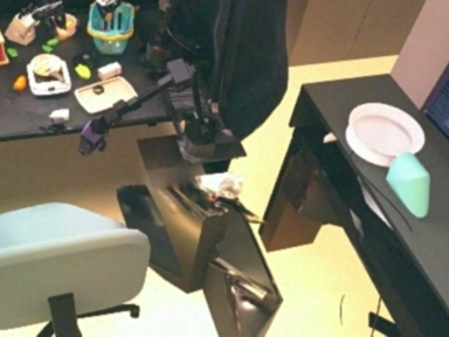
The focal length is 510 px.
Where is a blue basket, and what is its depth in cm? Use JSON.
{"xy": [114, 34], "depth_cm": 211.3}
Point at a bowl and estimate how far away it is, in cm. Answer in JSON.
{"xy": [375, 126], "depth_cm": 175.2}
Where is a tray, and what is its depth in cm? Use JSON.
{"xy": [90, 98], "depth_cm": 202.0}
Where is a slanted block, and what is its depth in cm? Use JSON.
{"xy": [20, 28], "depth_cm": 214.3}
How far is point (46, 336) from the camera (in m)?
2.034
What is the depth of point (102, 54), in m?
2.218
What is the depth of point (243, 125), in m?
1.939
